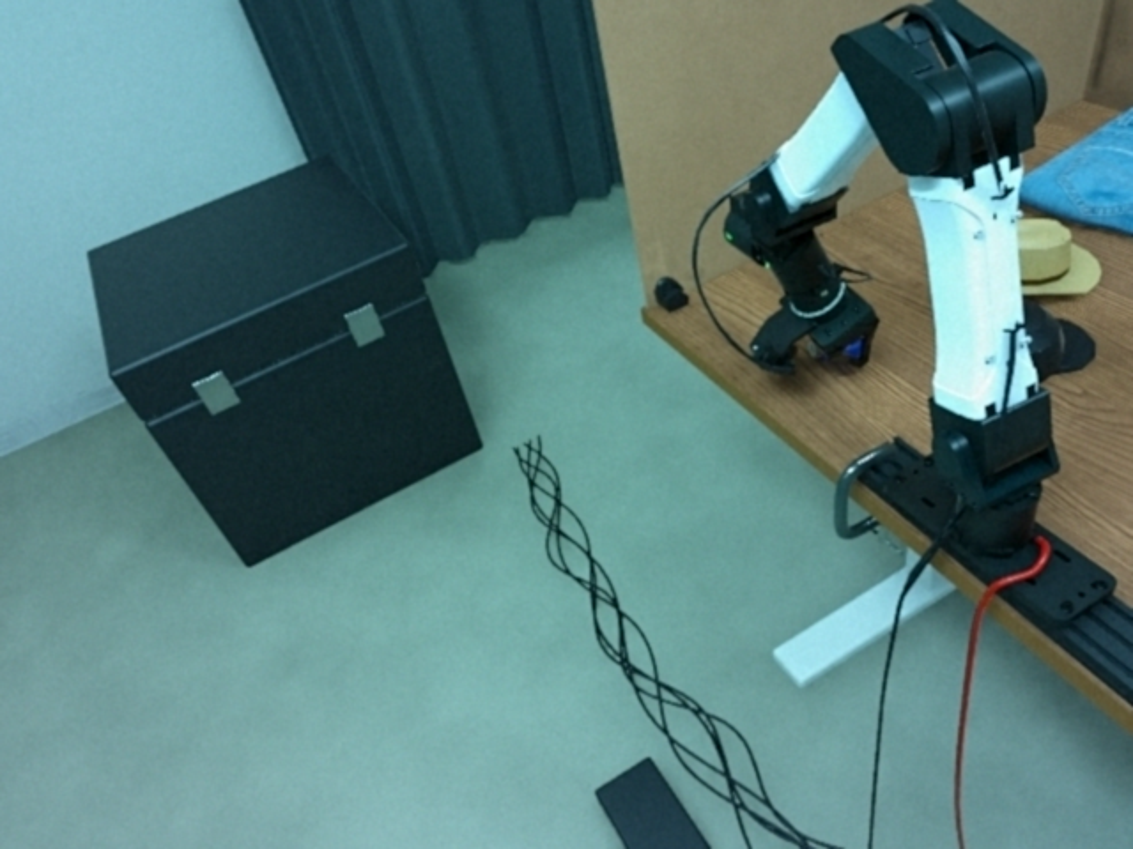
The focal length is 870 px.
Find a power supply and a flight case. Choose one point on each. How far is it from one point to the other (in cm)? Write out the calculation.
Power supply: at (647, 800), depth ≈ 138.3 cm
Flight case: at (234, 356), depth ≈ 169.9 cm
Difference in the image plane ≈ 107.0 cm
Depth difference = 169.9 - 138.3 = 31.6 cm
Distance = sqrt(difference in the image plane^2 + depth difference^2) = sqrt(107.0^2 + 31.6^2) = 111.6 cm
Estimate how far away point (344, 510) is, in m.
2.032
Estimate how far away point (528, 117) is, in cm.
266.2
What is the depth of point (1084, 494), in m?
0.825
